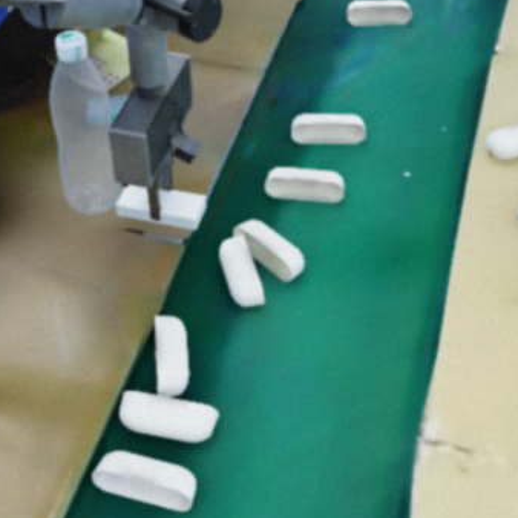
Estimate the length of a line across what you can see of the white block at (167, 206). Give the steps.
True size ≈ 10.8 cm
Edge pixels: (119, 198), (203, 213)
Size in pixels = sqrt((203 - 119)^2 + (213 - 198)^2) = 85 px
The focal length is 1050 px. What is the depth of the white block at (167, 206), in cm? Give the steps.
Distance = focal length * true size / size in pixels = 1050 * 10.8 / 85 = 133.4 cm
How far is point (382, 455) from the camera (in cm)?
117.1
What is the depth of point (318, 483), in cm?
114.2
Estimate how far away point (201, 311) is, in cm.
131.4
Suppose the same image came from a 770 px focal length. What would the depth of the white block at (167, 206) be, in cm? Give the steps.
Distance = focal length * true size / size in pixels = 770 * 10.8 / 85 = 97.8 cm
